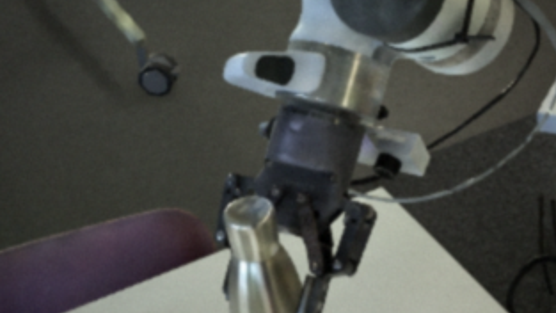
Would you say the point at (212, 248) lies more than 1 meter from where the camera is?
yes
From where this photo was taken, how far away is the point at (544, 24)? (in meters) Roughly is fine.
~1.5 meters
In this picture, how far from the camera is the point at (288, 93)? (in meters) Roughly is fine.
~1.5 meters
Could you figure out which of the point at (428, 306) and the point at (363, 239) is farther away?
the point at (428, 306)
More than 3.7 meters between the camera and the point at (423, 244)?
no
